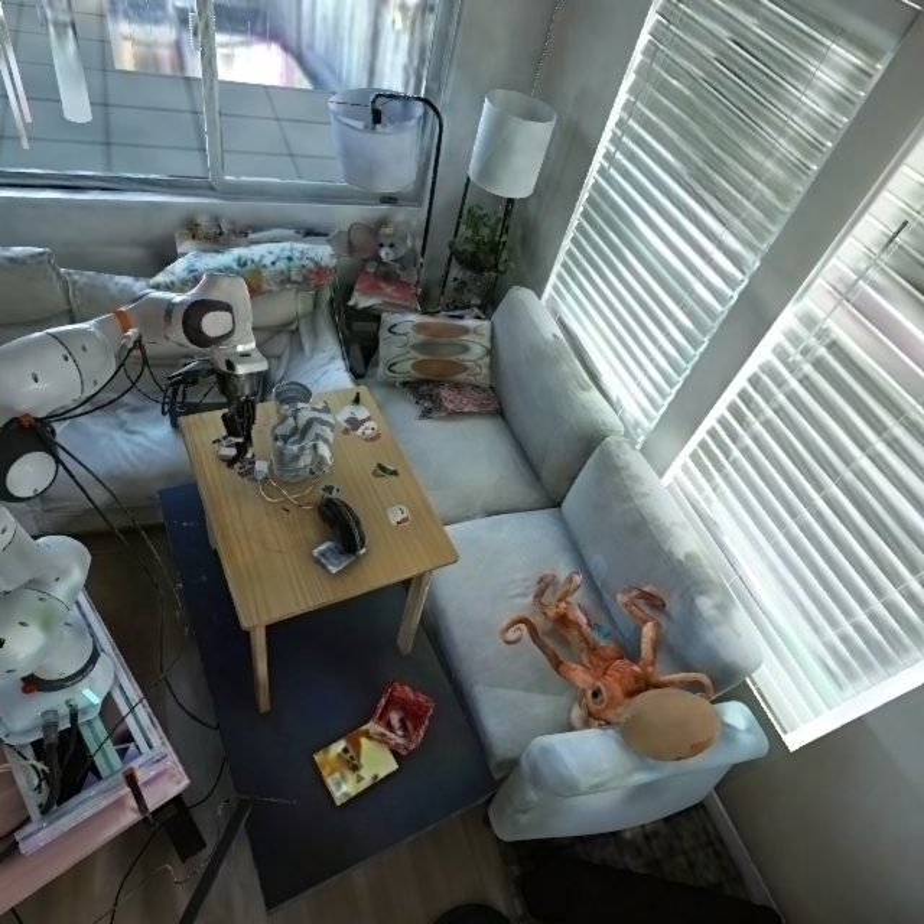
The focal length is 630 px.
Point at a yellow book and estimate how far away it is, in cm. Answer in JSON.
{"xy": [348, 773], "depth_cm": 161.7}
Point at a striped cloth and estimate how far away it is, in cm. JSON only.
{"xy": [308, 420], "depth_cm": 146.9}
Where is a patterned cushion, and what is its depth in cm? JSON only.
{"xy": [449, 350], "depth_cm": 257.6}
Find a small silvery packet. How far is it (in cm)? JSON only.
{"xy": [331, 553], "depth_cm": 139.3}
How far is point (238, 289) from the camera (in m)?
1.19
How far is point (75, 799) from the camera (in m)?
1.20
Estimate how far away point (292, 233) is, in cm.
263.6
